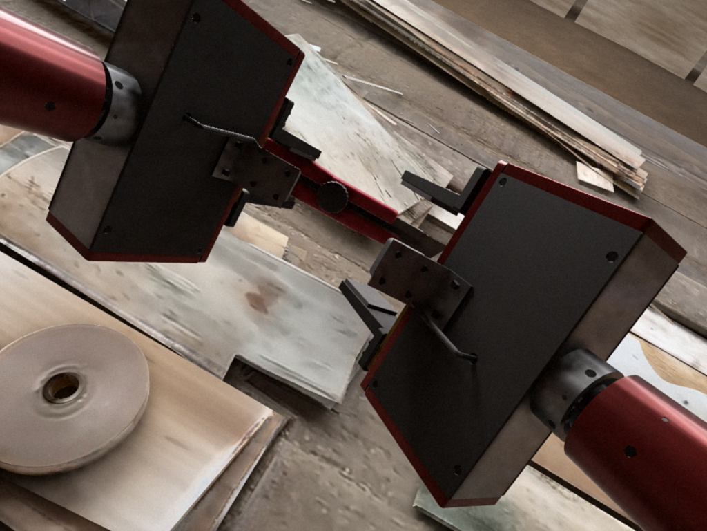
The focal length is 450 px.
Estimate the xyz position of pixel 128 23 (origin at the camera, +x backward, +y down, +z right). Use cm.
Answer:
(-21.7, -11.7, -10.9)

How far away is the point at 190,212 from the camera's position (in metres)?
0.266

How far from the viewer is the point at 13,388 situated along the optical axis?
0.327 meters

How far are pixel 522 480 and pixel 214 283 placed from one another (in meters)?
0.361

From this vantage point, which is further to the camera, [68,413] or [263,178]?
[68,413]

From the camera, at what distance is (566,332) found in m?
0.179

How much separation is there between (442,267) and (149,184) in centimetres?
15.8

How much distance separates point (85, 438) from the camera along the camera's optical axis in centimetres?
32.1

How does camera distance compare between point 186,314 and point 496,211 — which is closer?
point 496,211

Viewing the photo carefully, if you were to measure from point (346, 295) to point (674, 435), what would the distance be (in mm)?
200

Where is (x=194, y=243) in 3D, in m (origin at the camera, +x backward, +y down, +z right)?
(-0.283, -0.014, -0.101)

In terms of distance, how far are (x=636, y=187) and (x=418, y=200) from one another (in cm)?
50.2

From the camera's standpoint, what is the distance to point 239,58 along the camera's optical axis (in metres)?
0.233

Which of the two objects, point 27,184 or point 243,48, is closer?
point 243,48

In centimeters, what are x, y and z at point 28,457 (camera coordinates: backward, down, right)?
(-30.3, 13.0, -22.1)

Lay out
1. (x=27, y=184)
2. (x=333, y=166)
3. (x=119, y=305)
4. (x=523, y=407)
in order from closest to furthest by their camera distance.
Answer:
(x=523, y=407), (x=119, y=305), (x=27, y=184), (x=333, y=166)

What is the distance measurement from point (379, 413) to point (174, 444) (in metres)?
0.202

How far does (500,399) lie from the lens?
0.192 meters

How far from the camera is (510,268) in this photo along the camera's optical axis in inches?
8.15

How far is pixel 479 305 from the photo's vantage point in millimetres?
214

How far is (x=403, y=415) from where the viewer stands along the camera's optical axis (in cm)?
23.1

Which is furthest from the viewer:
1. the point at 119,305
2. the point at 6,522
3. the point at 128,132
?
the point at 119,305

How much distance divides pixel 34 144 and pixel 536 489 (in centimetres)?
62.9
